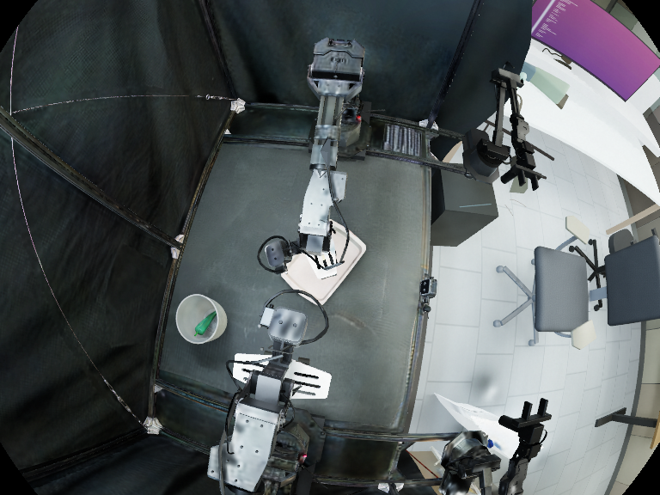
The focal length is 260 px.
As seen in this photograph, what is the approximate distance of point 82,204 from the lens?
35.5cm

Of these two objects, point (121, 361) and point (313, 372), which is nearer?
point (313, 372)

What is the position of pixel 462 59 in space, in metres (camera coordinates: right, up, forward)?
(0.405, 0.573, 0.591)

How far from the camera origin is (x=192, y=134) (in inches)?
28.01

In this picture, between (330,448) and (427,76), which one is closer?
(330,448)

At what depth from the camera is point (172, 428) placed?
1.891 ft

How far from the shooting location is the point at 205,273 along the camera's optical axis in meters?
0.72

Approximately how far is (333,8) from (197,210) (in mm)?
773

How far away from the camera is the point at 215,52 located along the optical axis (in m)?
0.64

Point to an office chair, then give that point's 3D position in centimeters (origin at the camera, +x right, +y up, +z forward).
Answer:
(573,296), at (135.3, -27.4, 100.5)

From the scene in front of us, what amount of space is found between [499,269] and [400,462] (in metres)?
1.28

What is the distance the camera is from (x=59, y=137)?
0.26m

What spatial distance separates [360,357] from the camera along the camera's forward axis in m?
0.66

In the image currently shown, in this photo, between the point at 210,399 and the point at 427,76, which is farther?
the point at 427,76

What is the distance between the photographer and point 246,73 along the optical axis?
2.508 feet

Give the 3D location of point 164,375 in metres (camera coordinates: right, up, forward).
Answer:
(-0.503, -0.388, 0.628)

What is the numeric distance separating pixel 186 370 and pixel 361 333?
0.52 m

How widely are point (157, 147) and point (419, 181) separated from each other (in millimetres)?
798
